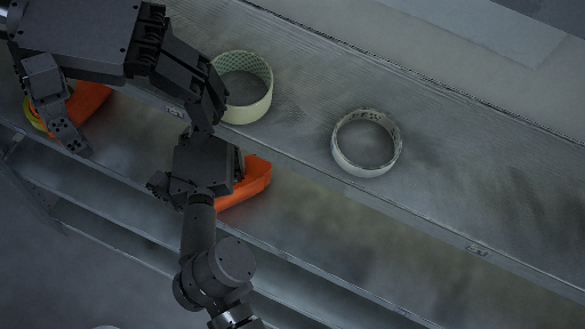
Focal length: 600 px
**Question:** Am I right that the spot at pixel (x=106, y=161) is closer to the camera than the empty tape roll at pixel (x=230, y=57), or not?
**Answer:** nope

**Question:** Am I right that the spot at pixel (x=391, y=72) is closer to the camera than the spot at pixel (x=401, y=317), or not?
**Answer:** yep

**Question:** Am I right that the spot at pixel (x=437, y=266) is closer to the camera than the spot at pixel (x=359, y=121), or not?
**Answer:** nope

